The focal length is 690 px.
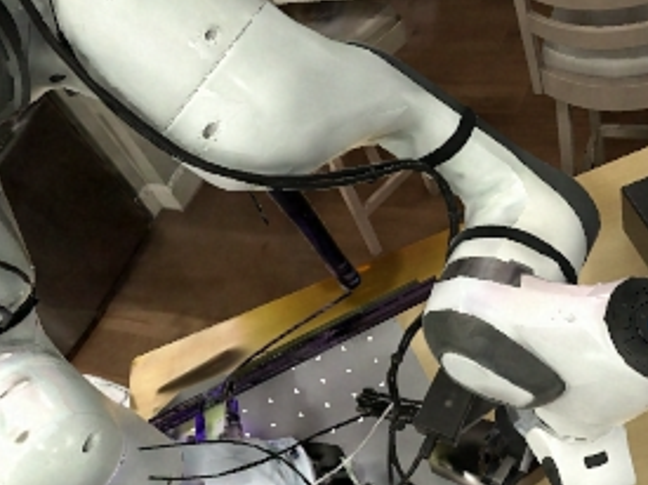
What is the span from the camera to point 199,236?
2.478 metres

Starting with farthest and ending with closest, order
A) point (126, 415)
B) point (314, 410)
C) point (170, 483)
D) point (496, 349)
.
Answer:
1. point (314, 410)
2. point (170, 483)
3. point (126, 415)
4. point (496, 349)

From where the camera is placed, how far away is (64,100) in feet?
7.425

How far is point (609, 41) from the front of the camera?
124.2cm

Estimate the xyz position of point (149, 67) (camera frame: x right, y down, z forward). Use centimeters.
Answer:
(-9.1, -9.2, 38.5)

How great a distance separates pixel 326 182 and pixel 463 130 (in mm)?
119

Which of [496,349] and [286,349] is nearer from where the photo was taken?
[496,349]

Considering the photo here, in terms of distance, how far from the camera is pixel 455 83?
253.2 cm

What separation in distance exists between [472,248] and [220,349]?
669 mm

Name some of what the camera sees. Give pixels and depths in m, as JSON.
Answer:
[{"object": "bar stool", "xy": [635, 20], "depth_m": 1.383}]

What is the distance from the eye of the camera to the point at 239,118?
15.55 inches

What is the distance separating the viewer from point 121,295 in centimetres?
241.9

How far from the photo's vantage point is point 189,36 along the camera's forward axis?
38.1 cm

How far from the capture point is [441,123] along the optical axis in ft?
1.589

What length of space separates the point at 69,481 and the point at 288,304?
23.18 inches

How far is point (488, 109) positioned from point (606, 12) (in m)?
0.947

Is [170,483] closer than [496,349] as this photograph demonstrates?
No

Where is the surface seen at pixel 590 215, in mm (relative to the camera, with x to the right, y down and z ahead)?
(201, -20, 512)
